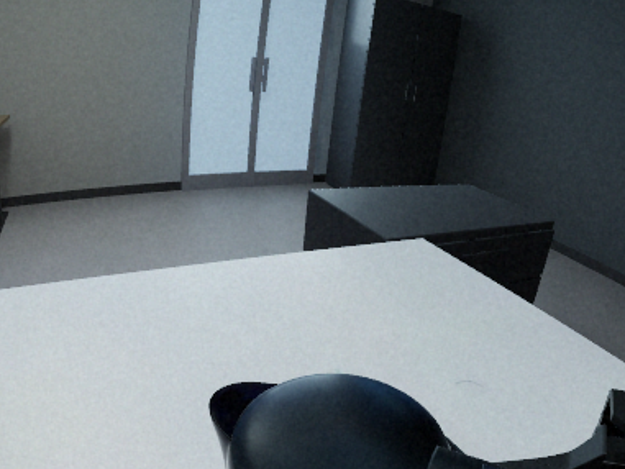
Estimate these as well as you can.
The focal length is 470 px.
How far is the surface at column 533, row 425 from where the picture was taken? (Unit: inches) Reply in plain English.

Looking through the camera, the surface at column 533, row 425 is about 20.7 inches away.

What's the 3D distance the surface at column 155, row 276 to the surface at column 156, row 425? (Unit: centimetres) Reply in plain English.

The 3D distance between the surface at column 155, row 276 and the surface at column 156, row 425 comes to 38.9 centimetres.

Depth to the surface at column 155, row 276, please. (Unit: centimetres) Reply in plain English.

In this image, the depth of the surface at column 155, row 276 is roughly 84.1 centimetres.

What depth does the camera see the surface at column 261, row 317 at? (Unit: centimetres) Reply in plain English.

The depth of the surface at column 261, row 317 is 74.3 centimetres.

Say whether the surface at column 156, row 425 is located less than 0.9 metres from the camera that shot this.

Yep.

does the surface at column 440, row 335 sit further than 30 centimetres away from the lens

Yep.

